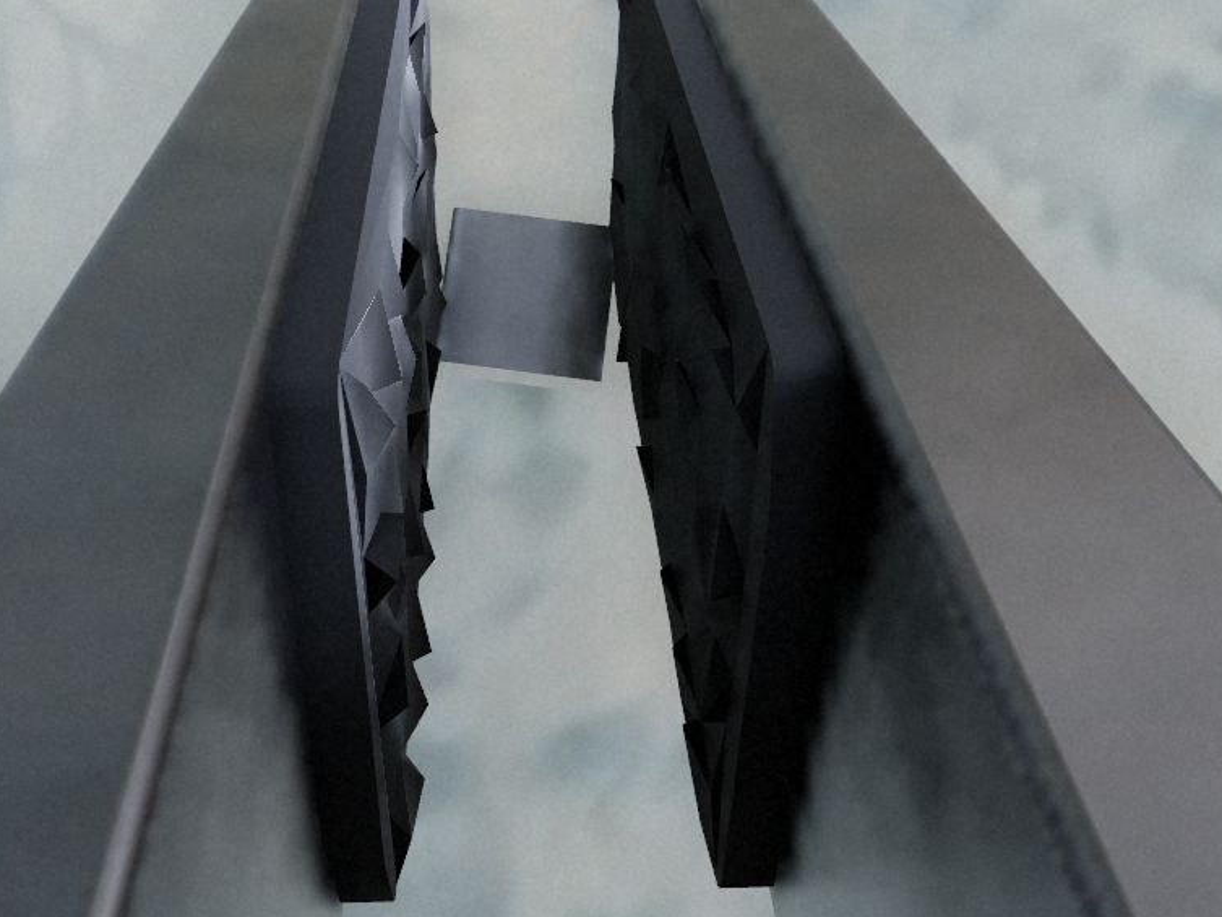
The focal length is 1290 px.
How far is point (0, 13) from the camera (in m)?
0.123
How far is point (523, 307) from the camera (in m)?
0.078
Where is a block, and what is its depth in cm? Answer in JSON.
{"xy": [502, 284], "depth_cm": 7.9}
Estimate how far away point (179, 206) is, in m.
0.042
